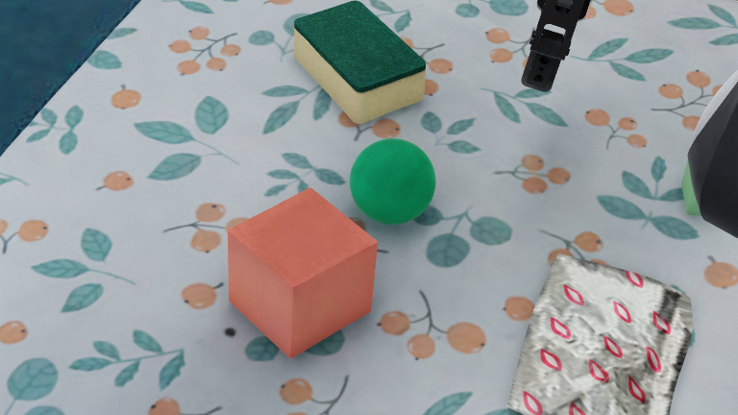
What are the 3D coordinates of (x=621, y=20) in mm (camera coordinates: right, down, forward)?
(224, -166, 1232)

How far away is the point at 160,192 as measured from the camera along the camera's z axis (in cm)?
103.3

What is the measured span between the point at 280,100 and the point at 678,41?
0.36 metres

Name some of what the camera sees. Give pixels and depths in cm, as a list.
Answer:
- orange cube block [315,268]: 88.8 cm
- green ball [378,188]: 98.1 cm
- silver foil packet [596,333]: 93.9 cm

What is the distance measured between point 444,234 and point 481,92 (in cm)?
17.6

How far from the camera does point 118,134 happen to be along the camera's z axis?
42.51 inches

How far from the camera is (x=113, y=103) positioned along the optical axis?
110.7 centimetres

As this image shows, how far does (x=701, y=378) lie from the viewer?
927mm

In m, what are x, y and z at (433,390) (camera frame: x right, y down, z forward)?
(0.042, 0.119, 0.906)

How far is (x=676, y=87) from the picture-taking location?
1.16 meters

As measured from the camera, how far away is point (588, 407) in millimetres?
892

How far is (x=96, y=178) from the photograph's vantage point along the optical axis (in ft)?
3.41

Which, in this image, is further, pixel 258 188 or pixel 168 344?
pixel 258 188

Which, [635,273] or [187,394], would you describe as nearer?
[187,394]

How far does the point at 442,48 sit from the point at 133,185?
30.6cm

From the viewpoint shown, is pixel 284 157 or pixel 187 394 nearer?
pixel 187 394

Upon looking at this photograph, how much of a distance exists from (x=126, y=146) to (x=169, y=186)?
0.06m

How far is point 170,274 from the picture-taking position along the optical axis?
3.185 ft
